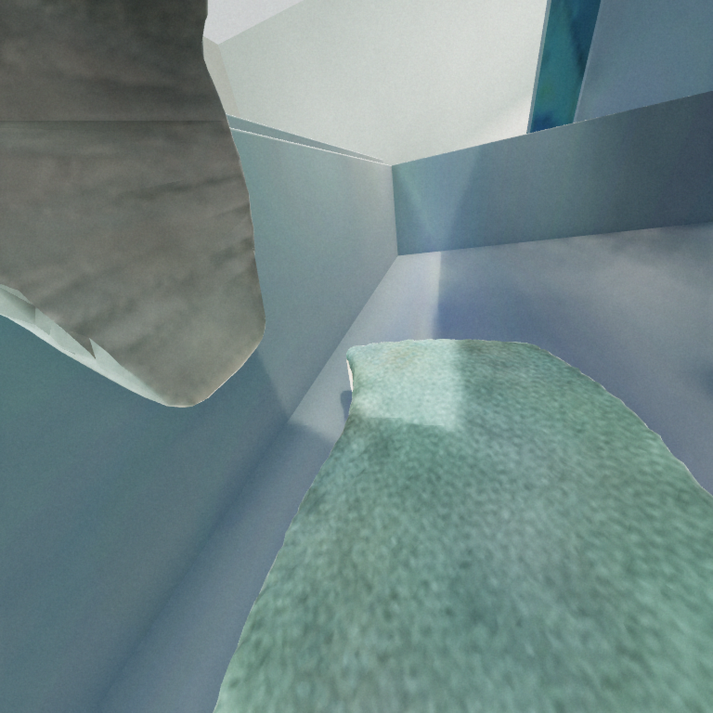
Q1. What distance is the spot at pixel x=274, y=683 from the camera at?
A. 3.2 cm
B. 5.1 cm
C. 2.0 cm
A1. A.

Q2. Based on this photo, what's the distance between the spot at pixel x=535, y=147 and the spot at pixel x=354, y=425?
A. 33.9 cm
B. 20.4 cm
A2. A.

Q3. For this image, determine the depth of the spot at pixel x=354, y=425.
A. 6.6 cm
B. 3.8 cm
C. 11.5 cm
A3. A.

